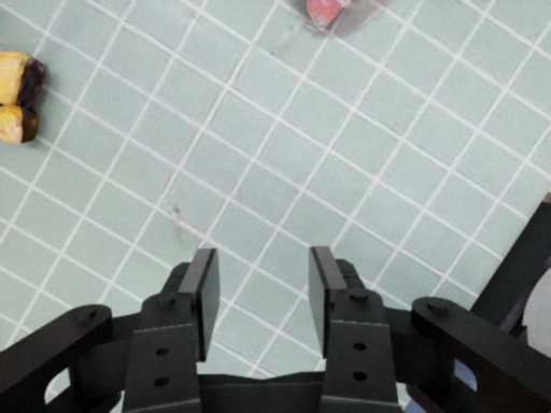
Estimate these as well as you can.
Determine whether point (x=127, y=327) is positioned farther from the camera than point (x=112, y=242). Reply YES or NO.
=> NO
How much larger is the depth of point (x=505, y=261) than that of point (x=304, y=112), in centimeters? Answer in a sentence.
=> My estimate is 7.3 centimeters.
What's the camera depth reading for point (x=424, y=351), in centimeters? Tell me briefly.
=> Roughly 10.6 centimeters.
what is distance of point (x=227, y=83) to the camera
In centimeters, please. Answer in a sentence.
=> Point (x=227, y=83) sits about 35.4 centimeters away.
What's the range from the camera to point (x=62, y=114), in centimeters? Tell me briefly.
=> Somewhere near 35.8 centimeters.
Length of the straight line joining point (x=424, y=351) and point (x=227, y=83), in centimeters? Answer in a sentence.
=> It comes to 29.2 centimeters.
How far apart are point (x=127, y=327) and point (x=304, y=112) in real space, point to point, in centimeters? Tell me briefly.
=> ~27.6 centimeters
